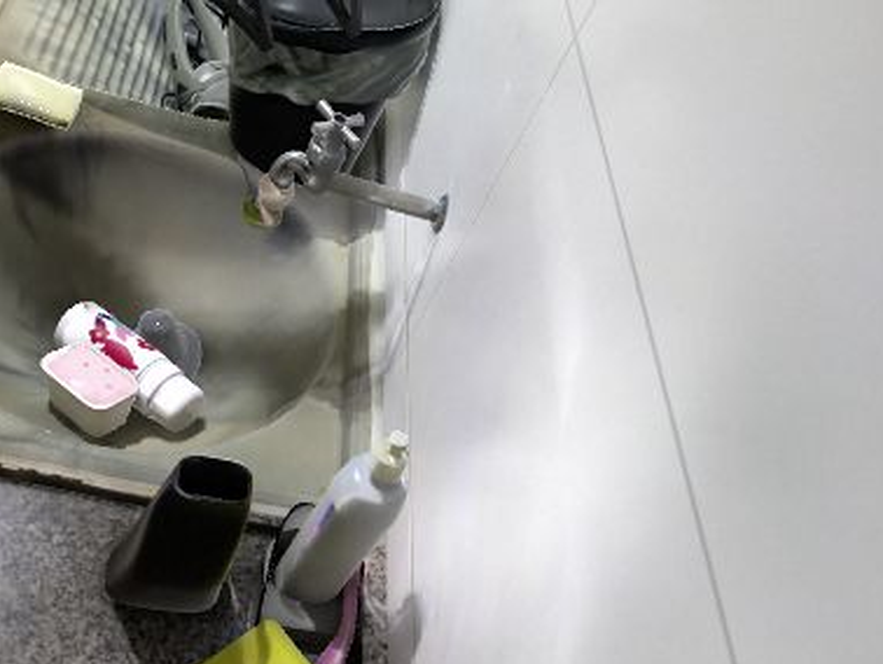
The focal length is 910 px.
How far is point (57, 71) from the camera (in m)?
1.214
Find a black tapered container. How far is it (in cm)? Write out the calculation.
Location: (190, 543)
Edges: (140, 516), (235, 554)
Span in the image = sqrt((235 - 140)**2 + (554 - 516)**2) = 102 px
Real span ~ 7.6 cm
Distance from the camera = focal length * real span / span in the image = 910 * 7.6 / 102 = 67.8 cm
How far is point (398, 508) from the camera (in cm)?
66.2
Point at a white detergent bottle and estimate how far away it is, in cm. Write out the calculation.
Location: (351, 517)
Edges: (311, 512), (370, 551)
Span in the image = sqrt((370 - 311)**2 + (551 - 512)**2) = 71 px
Real span ~ 5.5 cm
Distance from the camera = focal length * real span / span in the image = 910 * 5.5 / 71 = 70.5 cm
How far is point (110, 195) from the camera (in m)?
1.161
